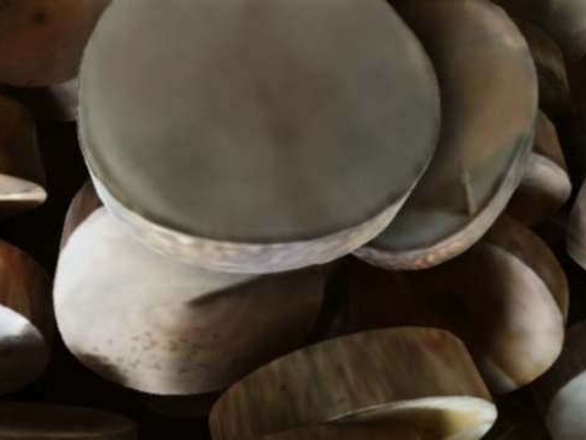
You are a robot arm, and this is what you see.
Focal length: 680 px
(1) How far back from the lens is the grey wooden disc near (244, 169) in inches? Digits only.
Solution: 5.3
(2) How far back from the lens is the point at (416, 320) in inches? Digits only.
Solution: 8.2
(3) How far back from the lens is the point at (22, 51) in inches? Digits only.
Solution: 6.4
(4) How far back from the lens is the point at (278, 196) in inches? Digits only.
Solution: 5.2
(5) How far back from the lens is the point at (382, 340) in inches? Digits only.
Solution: 6.2
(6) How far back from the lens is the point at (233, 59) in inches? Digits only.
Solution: 5.8
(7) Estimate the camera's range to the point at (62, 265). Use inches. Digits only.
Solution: 6.2
